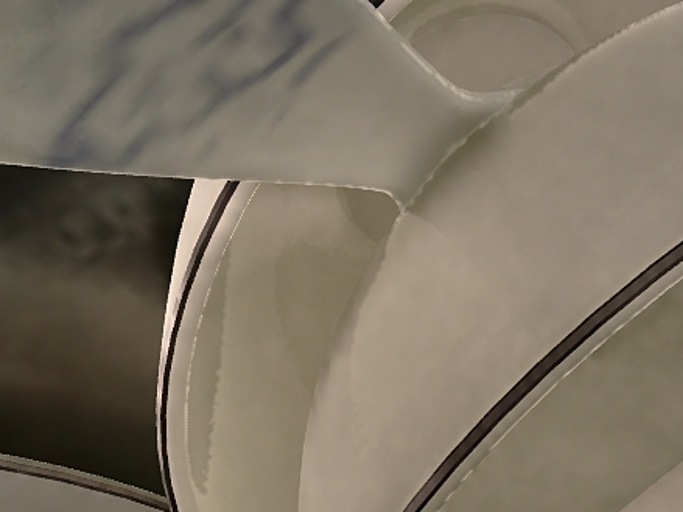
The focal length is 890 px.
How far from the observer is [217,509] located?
0.10 metres

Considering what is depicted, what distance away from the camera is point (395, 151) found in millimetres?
75

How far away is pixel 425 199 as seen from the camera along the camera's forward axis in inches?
3.30

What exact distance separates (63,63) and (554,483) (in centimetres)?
12.9

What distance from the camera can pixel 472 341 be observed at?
0.06m

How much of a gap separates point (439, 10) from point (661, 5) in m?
0.03

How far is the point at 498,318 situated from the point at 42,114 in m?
0.04

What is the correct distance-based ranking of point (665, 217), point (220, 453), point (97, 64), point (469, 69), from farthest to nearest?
point (469, 69), point (220, 453), point (665, 217), point (97, 64)

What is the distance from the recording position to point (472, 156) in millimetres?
81

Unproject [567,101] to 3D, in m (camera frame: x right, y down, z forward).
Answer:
(0.019, -0.013, 0.075)

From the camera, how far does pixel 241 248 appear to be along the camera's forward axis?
124mm

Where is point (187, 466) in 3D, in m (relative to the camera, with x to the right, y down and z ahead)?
(-0.016, 0.021, 0.090)

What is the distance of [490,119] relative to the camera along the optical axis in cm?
8.7

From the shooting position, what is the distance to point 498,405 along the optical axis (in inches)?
2.30

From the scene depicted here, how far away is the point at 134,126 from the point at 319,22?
1.2 centimetres

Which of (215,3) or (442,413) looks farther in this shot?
(442,413)

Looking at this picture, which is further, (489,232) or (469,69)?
(469,69)

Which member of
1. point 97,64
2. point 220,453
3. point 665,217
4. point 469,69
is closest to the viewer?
point 97,64

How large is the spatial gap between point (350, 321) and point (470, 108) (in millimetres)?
23

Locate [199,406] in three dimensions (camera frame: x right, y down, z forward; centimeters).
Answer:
(-1.6, 1.8, 10.3)

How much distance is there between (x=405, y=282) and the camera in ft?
0.25

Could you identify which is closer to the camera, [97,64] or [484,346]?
[97,64]

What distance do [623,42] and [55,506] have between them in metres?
0.11
